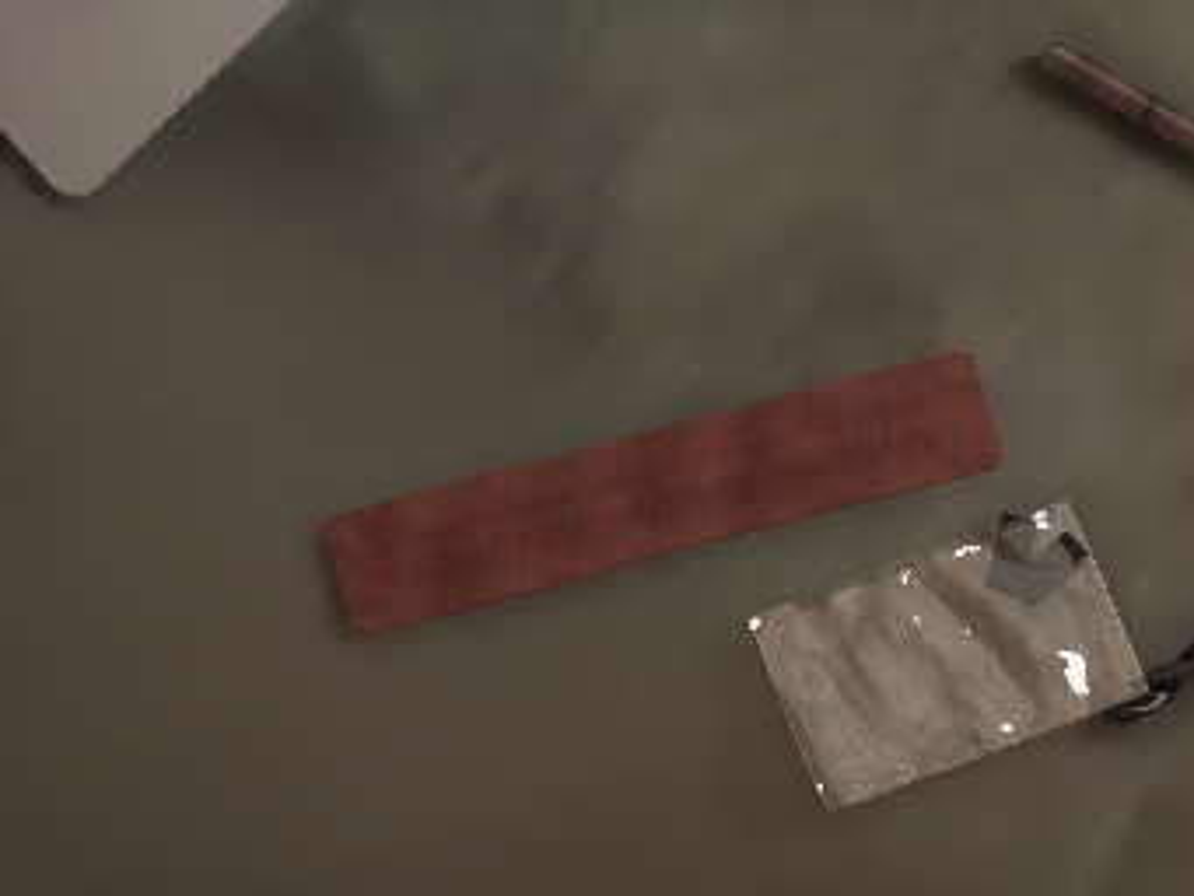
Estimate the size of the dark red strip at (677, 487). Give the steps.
True size ≈ 11.8 cm
Endpoints: (339, 577), (987, 406)
Size in pixels = √((987 − 339)² + (577 − 406)²) = 670 px
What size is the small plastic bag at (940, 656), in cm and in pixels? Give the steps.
True size ≈ 6.0 cm
Endpoints: (788, 717), (1106, 590)
Size in pixels = √((1106 − 788)² + (717 − 590)²) = 342 px
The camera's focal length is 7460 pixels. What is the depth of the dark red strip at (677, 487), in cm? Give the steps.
Distance = focal length × true size / size in pixels = 7460 × 11.8 / 670 = 131.4 cm
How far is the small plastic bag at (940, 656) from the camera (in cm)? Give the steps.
Distance = focal length × true size / size in pixels = 7460 × 6.0 / 342 = 130.9 cm
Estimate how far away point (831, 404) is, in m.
1.31
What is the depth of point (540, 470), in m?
1.31
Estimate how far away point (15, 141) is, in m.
1.32
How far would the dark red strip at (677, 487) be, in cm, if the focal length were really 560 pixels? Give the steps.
Distance = focal length × true size / size in pixels = 560 × 11.8 / 670 = 9.9 cm
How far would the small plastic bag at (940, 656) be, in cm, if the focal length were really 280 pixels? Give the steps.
Distance = focal length × true size / size in pixels = 280 × 6.0 / 342 = 4.9 cm
